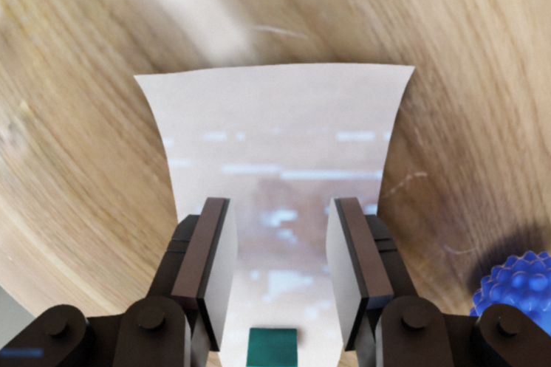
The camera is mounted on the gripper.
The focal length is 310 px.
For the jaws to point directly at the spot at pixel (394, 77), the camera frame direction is up.
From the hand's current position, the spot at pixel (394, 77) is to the right.
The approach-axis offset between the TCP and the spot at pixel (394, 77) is 0.8 in.
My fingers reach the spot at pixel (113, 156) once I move 2.6 in to the left, 0.3 in up and 1.3 in forward.
